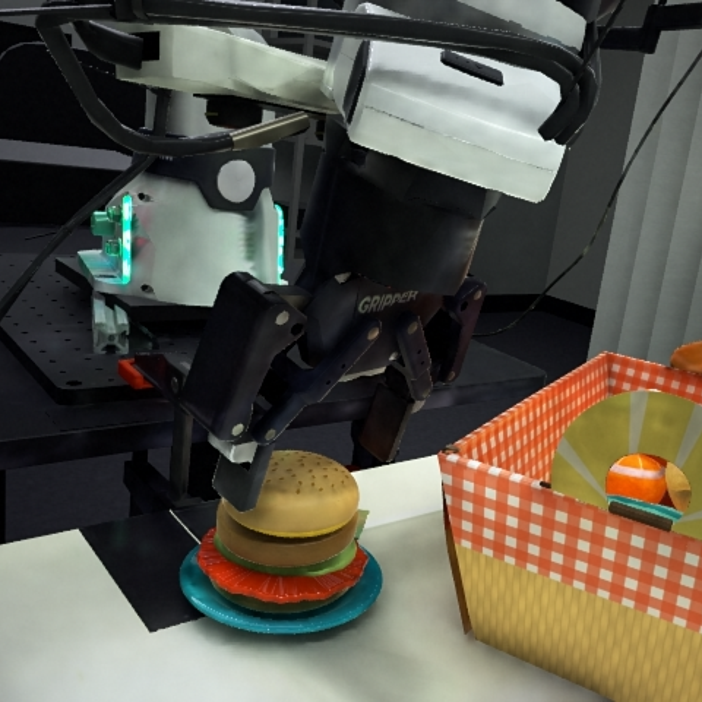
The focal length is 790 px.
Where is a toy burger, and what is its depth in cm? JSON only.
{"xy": [297, 575], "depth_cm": 37.0}
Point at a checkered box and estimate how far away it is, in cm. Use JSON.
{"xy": [597, 614], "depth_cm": 33.7}
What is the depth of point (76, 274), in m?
0.742
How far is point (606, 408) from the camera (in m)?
0.321
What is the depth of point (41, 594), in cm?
36.8
